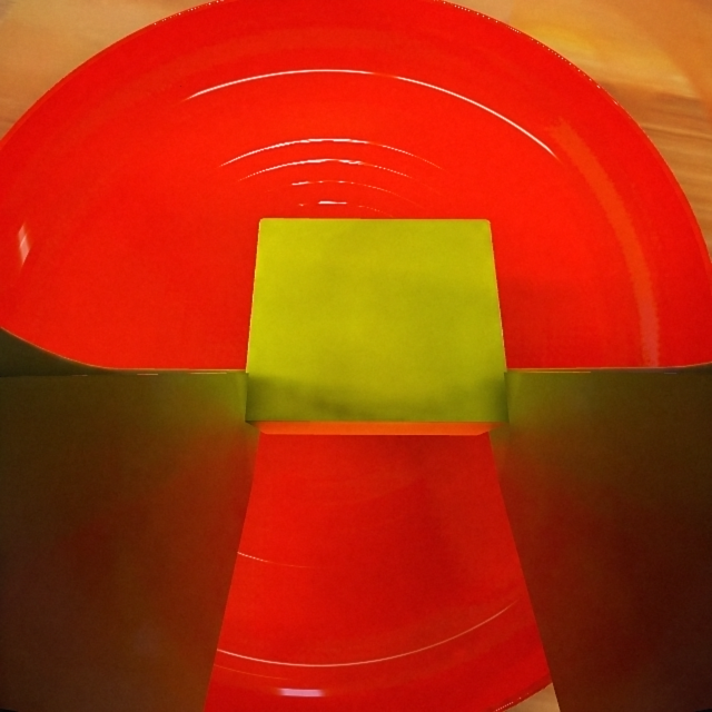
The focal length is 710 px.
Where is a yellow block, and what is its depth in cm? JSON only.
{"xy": [340, 308], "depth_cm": 11.4}
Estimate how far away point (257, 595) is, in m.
0.16
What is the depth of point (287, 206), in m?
0.19
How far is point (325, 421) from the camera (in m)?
0.10
